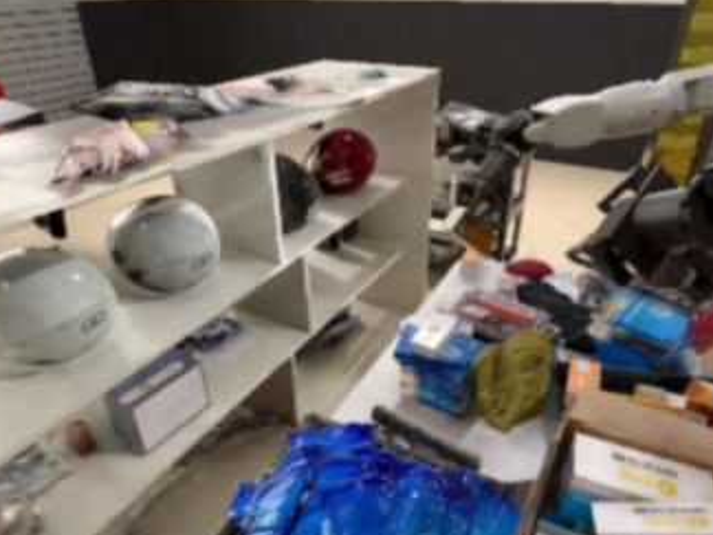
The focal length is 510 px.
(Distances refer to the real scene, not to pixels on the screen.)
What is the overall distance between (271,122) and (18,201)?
0.571 m

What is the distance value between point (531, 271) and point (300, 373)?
1115 millimetres

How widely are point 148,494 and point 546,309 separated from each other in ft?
4.161

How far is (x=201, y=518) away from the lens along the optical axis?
58.96 inches

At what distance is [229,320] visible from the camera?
1716 mm

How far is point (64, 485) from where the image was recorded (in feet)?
3.919

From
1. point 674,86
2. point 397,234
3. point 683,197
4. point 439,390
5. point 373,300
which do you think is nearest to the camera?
point 683,197

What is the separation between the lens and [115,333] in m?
1.191

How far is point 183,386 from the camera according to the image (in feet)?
4.302

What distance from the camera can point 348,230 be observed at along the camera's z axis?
226.5 centimetres

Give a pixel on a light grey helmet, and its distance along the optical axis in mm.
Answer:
[168, 263], 1237 mm

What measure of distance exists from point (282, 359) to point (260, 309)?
24.1 centimetres

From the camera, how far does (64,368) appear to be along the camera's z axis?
108.6 cm

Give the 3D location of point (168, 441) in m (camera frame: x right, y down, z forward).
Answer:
(-0.480, 0.444, 1.304)

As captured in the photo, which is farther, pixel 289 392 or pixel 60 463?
pixel 289 392

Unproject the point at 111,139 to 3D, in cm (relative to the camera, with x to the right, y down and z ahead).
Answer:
(-42.3, -22.0, 88.4)

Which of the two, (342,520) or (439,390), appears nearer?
(342,520)

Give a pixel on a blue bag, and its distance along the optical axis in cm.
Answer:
[289, 470], 66.1 cm

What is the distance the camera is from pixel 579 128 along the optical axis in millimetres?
998
